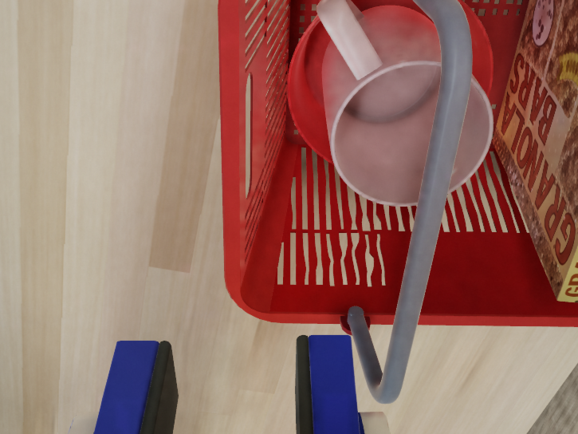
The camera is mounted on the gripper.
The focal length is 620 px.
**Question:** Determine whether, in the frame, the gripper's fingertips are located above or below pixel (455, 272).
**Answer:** below

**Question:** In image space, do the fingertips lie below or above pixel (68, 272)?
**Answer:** below

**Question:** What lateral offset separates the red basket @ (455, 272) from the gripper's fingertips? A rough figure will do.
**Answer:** right: 11 cm

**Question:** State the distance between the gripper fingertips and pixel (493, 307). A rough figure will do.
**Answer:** 24 cm

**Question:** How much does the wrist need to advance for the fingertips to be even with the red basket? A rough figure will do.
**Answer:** 18 cm

